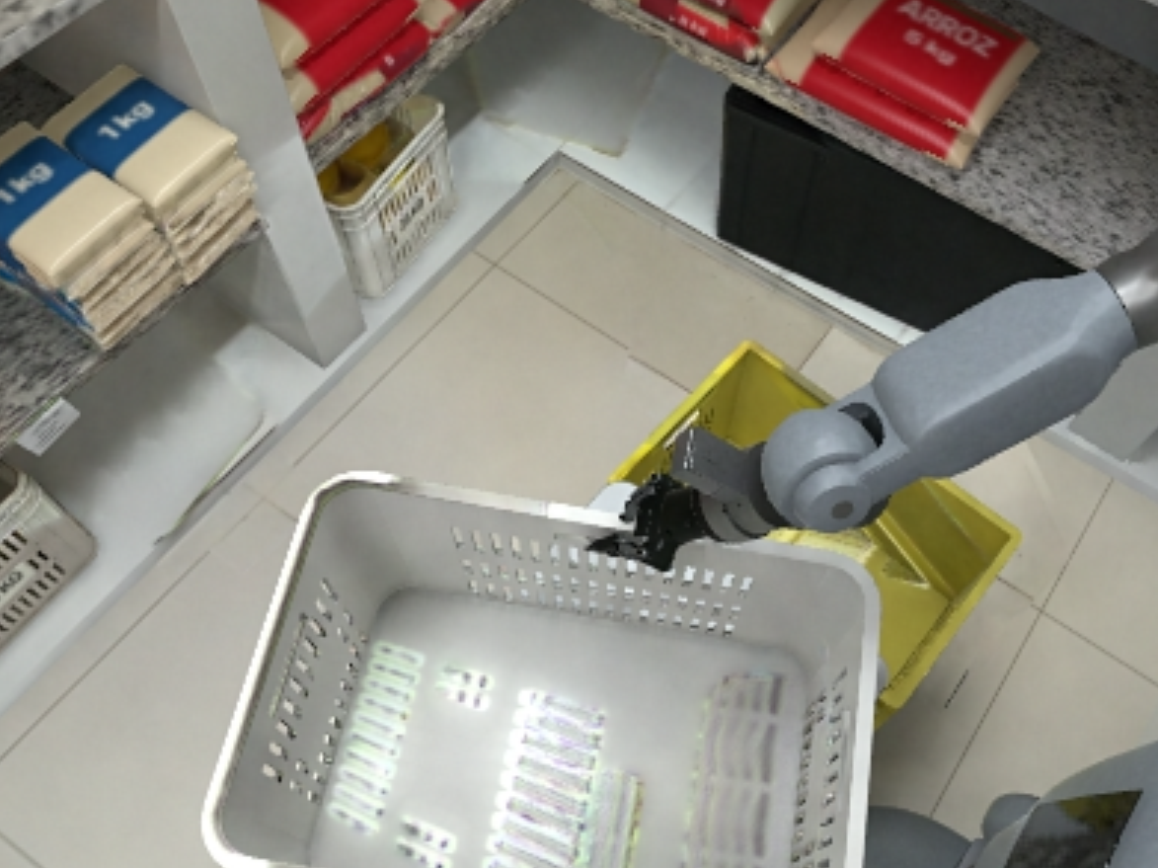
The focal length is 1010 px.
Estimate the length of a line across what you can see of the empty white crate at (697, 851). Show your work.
Physical size ≈ 55.8 cm
Edges: (248, 668), (870, 771)
Size in the image = √((870 − 248)² + (771 − 668)²) = 630 px
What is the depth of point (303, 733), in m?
1.010
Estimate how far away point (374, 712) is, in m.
1.157
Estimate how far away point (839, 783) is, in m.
0.948
